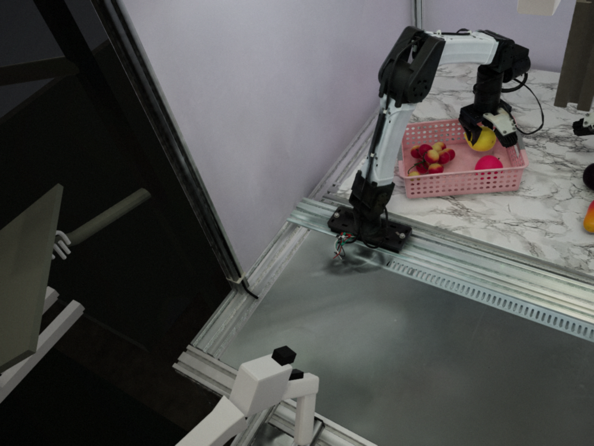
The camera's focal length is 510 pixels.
i need the depth for the spot at pixel (535, 326)

Roughly 101.7 cm.

Calculate the distance from the spot at pixel (550, 238) to the spot at pixel (469, 253).

Roughly 17.8 cm.

Using depth, how far is the spot at pixel (424, 141) from the spot at pixel (535, 326)?

Roughly 61.7 cm.

Camera distance of the spot at pixel (424, 141)?

Roughly 144.2 cm.

How far does the spot at pixel (573, 421) lie from the point of view of this shot?

Roughly 88.9 cm.

Find how much deeper the spot at pixel (151, 366) is than the spot at pixel (531, 158) in this image.

Roughly 69.4 cm.

Based on this photo, what's the distance between the spot at pixel (531, 158) and the spot at pixel (151, 366)?

Roughly 154.2 cm.

